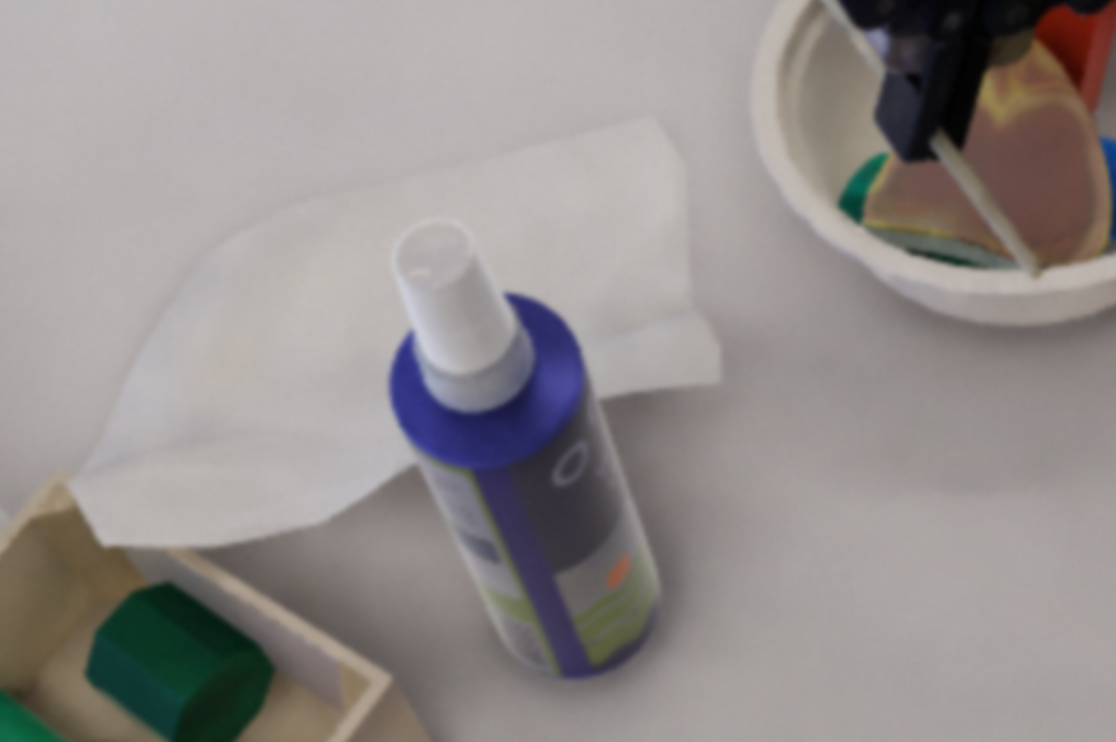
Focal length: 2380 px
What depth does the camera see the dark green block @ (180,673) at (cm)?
69.0 centimeters
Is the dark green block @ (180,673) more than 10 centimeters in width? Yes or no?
No
